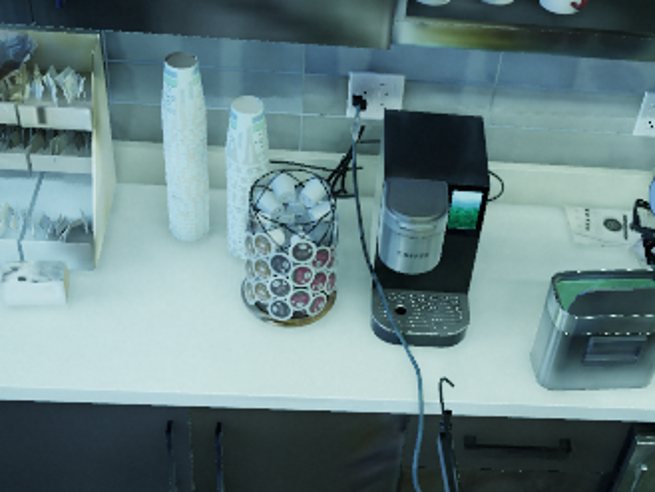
The coffee pod carousel seen at (291,267) and the coffee maker seen at (433,234) are 0.3 m apart.
In this image, the depth of the point at (80,363) is roughly 2.0 m.
Measured point to point, the cabinet door seen at (343,467) and the point at (50,118) are 0.9 m apart.
